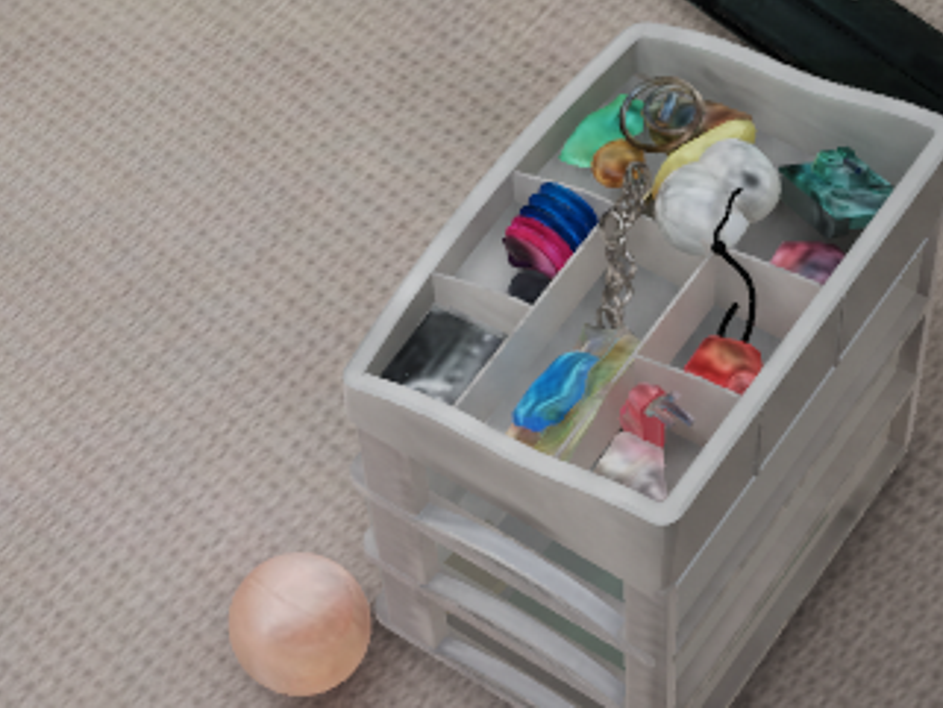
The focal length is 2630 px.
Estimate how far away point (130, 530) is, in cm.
123.3
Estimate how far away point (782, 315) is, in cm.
101.4
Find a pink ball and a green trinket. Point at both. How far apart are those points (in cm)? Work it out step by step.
Pink ball: at (292, 597), depth ≈ 113.6 cm
Green trinket: at (591, 139), depth ≈ 108.2 cm
Offset across the image ≈ 23.0 cm
Depth offset = 113.6 − 108.2 = 5.4 cm
Total distance = √(offset across the image² + depth offset²) = √(23.0² + 5.4²) = 23.6 cm
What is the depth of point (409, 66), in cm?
136.8
